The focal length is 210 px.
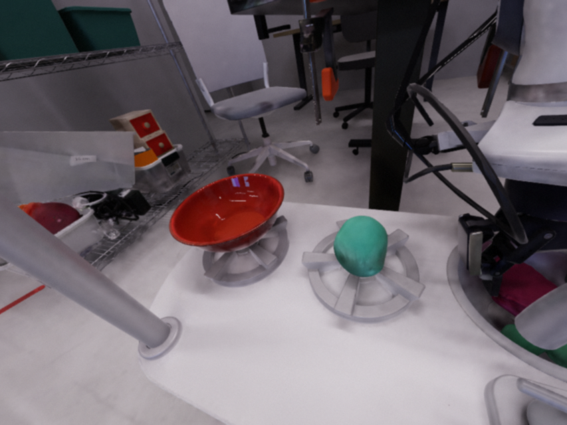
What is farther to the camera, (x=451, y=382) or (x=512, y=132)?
(x=451, y=382)

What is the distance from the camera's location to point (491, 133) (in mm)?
134

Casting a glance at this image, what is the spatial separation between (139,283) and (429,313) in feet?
3.519

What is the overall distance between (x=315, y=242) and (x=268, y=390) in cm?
17.9

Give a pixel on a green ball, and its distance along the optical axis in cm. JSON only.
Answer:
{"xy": [354, 252], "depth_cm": 20.7}

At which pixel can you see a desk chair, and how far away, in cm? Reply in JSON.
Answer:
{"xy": [237, 51], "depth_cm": 131.7}

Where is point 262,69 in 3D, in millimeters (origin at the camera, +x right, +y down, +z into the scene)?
(-120, -914, 1390)

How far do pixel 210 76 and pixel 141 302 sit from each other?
3.987 ft

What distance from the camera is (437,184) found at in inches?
39.59

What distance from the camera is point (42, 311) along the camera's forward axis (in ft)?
3.152

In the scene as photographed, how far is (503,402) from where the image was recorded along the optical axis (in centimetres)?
14.0

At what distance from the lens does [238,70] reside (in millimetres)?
1362

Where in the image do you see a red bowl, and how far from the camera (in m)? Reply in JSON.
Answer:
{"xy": [247, 212], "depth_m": 0.369}

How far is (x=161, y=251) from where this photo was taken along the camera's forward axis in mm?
1089

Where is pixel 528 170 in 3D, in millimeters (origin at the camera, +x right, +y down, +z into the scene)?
(143, -24, 112)

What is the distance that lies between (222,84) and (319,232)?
1.369 m

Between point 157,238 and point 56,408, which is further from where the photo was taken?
point 157,238

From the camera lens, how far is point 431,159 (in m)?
1.183

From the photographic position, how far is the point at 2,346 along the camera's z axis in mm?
868

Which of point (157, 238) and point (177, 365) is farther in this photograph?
point (157, 238)
